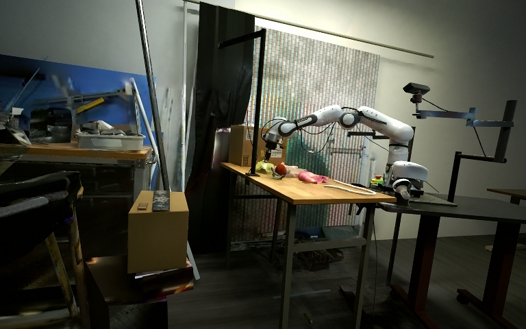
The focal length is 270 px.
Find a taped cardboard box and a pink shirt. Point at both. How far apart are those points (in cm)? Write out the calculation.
Taped cardboard box: at (153, 217), depth ≈ 102.8 cm
Pink shirt: at (319, 179), depth ≈ 159.0 cm
Offset in the image plane ≈ 76.9 cm
Depth offset = 159.0 - 102.8 = 56.2 cm
Distance = √(offset in the image plane² + depth offset²) = √(76.9² + 56.2²) = 95.2 cm
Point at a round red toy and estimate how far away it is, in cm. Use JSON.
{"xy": [277, 174], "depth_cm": 157.0}
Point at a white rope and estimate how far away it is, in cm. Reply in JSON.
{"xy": [374, 193], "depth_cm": 133.2}
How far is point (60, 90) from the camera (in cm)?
205.6
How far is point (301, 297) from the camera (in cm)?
192.6
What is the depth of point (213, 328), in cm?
154.9
